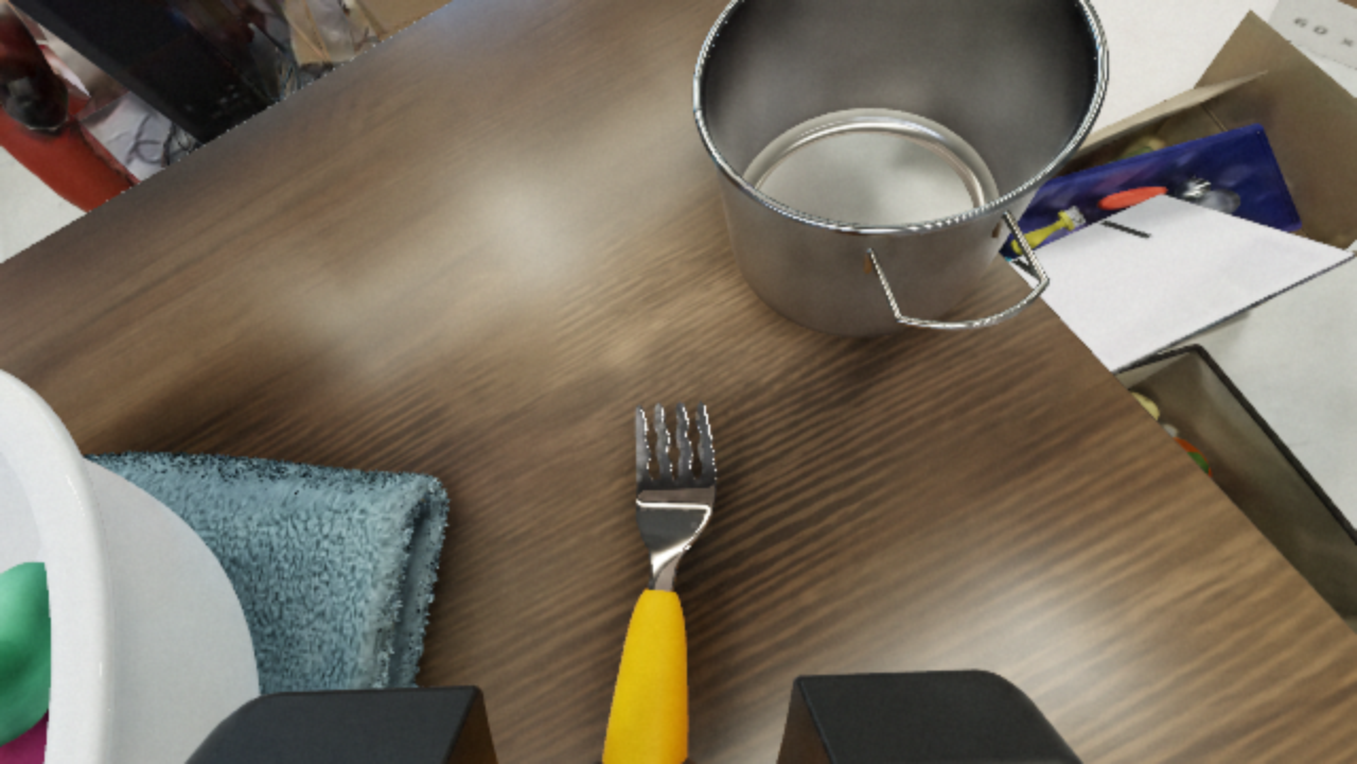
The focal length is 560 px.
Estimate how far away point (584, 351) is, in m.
0.201
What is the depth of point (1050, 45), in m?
0.143
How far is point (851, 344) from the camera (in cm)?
18.3
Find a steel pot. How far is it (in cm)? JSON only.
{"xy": [908, 145], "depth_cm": 20.2}
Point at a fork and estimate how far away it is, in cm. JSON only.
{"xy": [662, 508], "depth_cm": 16.5}
